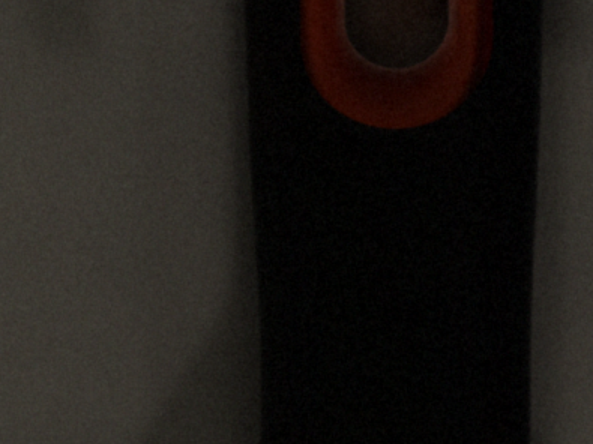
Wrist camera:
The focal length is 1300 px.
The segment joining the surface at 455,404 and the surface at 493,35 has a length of 1.7 inches.
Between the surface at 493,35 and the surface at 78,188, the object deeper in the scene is the surface at 78,188.
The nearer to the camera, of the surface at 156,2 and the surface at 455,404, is the surface at 455,404.
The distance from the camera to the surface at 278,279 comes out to 5.9 inches.
